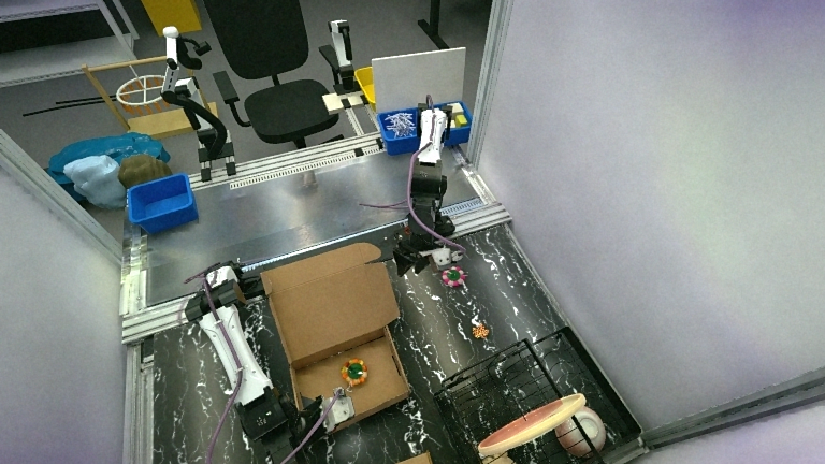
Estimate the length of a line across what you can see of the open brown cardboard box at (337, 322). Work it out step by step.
Real size ≈ 41.3 cm
Endpoints: (319, 254), (364, 417)
Apparent size = √((364 − 319)² + (417 − 254)²) = 169 px
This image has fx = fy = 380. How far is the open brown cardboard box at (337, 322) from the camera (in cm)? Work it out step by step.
Distance = focal length × real size / apparent size = 380 × 41.3 / 169 = 92.9 cm
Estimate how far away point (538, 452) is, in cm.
92.1
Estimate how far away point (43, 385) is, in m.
0.795
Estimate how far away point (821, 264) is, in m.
0.545
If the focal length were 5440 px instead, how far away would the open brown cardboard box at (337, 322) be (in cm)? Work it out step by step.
Distance = focal length × real size / apparent size = 5440 × 41.3 / 169 = 1329.4 cm
